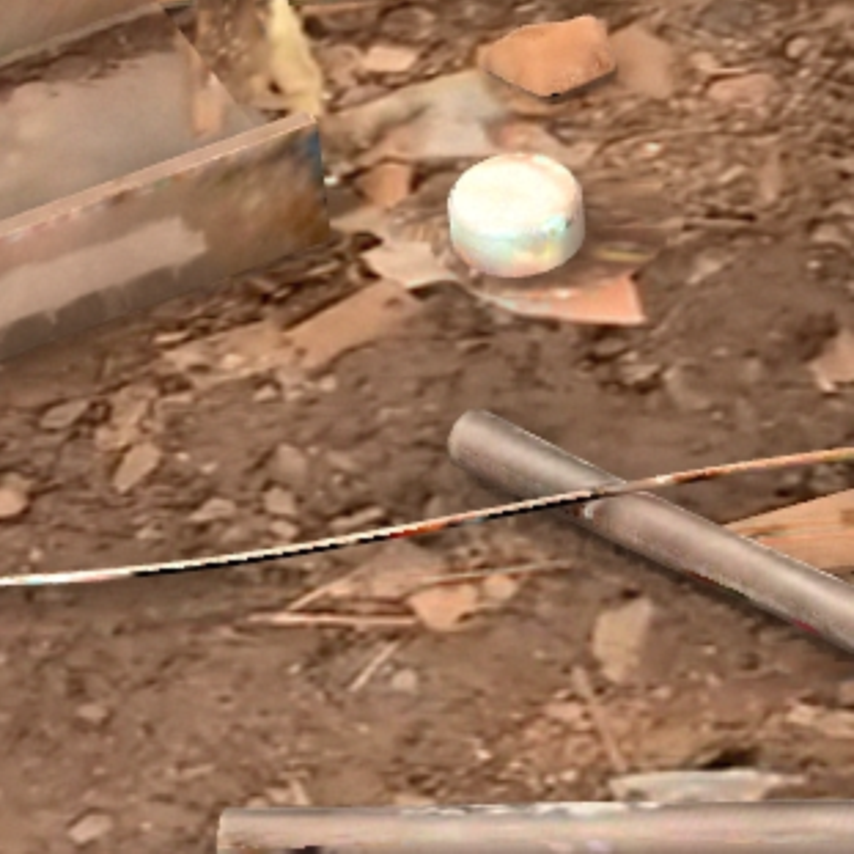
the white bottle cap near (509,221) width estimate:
0.03 meters
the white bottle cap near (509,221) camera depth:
1.86 meters
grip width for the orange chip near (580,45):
0.03 meters
